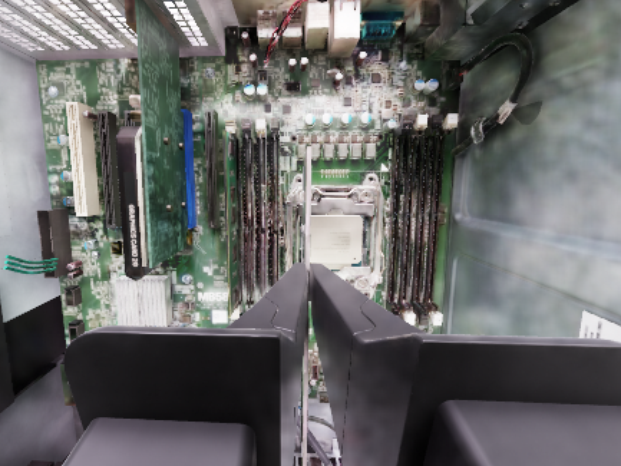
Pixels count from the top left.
Input: Which is closest to the camera between the memory module at <233, 284> and the graphics card at <161, 115>?
Output: The graphics card
Input: Let me know the depth of the point at <428, 45>. (Unit: centimetres)
Output: Approximately 21 centimeters
Input: How much more distant than the point at <270, 310> is the point at <3, 459> in centimetres?
Output: Approximately 12 centimeters
Input: Please report the distance between the lens and the point at <220, 121>. (Unit: centimetres)
Output: Approximately 21 centimeters
Input: Camera distance of the point at <195, 210> in centimetres?
Output: Approximately 22 centimeters
Input: Distance of the point at <349, 152> from the lens in centimetres?
Output: Approximately 22 centimeters
Input: Need depth of the point at <284, 99> from the camera. (Unit: centimetres)
Output: Approximately 21 centimeters
